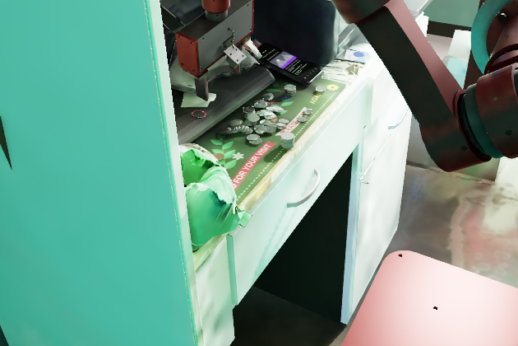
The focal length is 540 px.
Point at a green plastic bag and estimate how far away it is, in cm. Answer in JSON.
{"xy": [211, 204], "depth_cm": 74.1}
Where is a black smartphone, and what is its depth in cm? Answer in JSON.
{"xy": [304, 76], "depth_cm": 122.5}
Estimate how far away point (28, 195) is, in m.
0.866
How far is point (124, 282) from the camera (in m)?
0.851
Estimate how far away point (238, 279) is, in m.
0.909
